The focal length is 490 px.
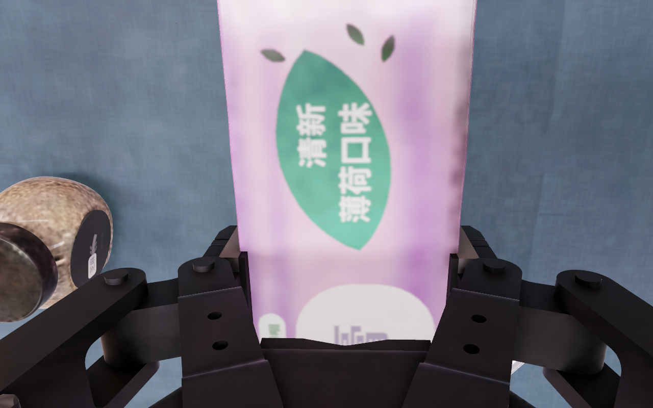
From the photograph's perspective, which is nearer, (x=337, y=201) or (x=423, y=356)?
(x=423, y=356)

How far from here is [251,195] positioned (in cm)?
11.9

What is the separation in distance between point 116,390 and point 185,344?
3.8cm

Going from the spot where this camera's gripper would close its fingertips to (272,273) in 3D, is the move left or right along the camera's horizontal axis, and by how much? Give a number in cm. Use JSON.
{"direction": "left", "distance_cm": 2.1}

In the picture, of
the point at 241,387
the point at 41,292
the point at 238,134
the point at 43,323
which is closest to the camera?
the point at 241,387

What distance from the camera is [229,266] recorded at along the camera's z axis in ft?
0.374

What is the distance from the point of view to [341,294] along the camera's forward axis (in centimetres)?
12.7

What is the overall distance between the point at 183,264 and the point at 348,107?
0.053 meters

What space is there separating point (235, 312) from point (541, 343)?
0.067m

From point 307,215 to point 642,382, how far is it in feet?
0.243

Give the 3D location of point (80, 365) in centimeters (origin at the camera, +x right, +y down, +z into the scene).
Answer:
(-4.6, 3.0, 9.2)

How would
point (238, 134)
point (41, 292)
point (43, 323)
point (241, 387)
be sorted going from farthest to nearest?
1. point (41, 292)
2. point (238, 134)
3. point (43, 323)
4. point (241, 387)

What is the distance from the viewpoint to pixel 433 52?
10.5cm

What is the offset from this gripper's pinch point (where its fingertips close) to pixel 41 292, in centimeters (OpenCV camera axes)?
(-19.0, 4.5, 15.8)

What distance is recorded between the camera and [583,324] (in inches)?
3.80

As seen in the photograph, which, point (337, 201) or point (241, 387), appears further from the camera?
point (337, 201)

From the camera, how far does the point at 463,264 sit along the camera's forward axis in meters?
0.118

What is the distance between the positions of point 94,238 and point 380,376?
342mm

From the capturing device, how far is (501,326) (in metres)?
0.081

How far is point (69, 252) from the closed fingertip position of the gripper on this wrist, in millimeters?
257

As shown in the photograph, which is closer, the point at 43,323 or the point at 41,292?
the point at 43,323

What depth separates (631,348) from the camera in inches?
3.34

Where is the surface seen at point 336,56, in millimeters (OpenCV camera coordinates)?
(2, -32, 106)

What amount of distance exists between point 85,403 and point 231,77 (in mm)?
73

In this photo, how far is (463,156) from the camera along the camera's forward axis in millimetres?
112

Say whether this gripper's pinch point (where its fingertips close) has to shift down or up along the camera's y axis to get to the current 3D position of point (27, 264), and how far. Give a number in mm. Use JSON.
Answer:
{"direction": "down", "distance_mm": 26}

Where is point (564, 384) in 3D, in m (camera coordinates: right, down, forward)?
(0.051, 0.039, 0.104)
